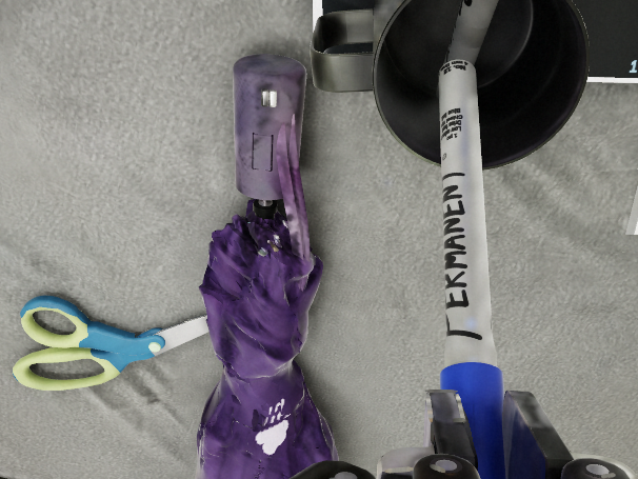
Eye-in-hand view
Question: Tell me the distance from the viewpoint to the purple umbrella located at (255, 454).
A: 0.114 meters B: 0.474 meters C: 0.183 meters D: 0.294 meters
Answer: B

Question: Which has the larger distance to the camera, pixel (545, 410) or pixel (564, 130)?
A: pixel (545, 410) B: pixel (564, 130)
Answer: A

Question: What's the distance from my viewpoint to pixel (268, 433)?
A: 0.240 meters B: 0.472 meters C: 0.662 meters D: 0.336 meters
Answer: B

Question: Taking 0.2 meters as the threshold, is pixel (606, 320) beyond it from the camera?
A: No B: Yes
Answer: B

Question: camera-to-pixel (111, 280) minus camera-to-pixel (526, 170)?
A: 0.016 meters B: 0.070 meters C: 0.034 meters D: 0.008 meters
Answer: B

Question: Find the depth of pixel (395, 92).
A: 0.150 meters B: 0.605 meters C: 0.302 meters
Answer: C

